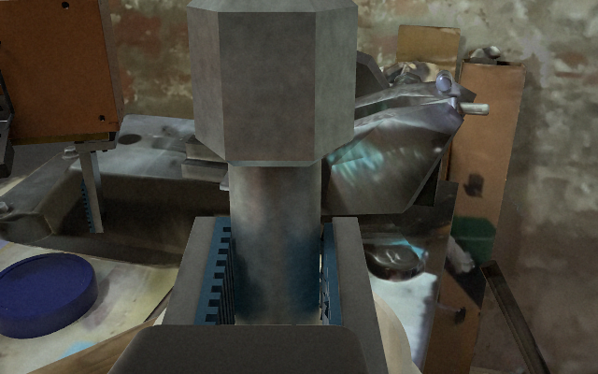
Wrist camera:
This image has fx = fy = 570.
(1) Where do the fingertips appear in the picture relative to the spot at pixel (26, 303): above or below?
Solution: above
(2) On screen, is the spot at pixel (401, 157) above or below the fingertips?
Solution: above
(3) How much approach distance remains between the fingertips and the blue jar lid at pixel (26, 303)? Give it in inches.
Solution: 8.1 inches
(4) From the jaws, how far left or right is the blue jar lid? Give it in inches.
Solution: left 7.8 inches
